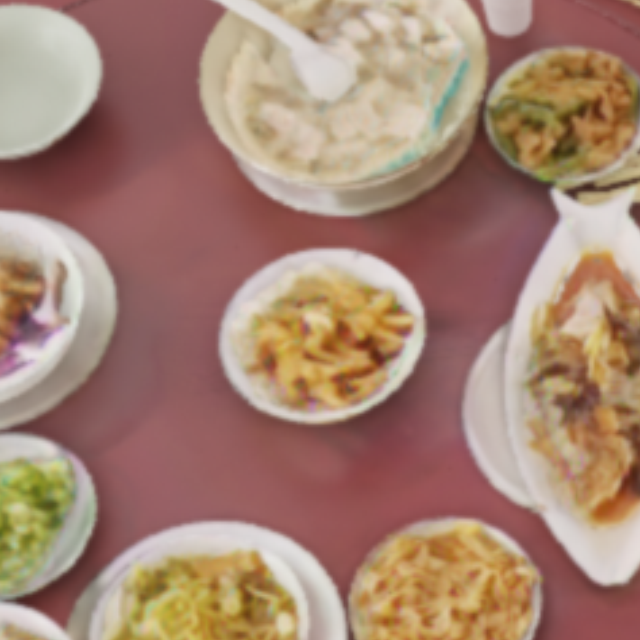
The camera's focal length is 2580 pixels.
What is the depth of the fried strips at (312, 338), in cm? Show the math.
Actual span ≈ 17.0 cm
Opposite edges: (240, 310), (396, 372)
Span in the image = √((396 - 240)² + (372 - 310)²) = 168 px
Depth = focal length · actual span / span in the image = 2580 · 17.0 / 168 = 261.1 cm
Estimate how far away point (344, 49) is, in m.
2.77
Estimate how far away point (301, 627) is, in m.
2.42
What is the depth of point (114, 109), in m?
2.78
